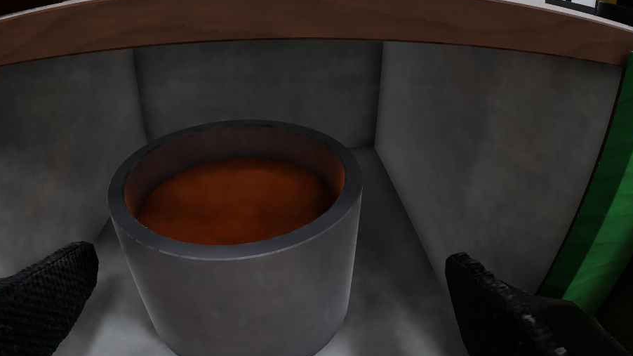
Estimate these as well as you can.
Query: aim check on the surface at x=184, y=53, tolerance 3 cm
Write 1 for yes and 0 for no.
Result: 0
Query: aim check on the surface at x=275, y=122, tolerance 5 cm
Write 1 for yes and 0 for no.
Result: 1
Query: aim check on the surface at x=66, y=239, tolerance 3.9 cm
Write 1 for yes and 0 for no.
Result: 0
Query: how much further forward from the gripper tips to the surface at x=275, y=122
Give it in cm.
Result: Roughly 3.5 cm
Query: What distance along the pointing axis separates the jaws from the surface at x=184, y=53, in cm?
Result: Roughly 9.8 cm
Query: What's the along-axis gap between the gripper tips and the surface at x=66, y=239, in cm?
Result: Roughly 1.6 cm
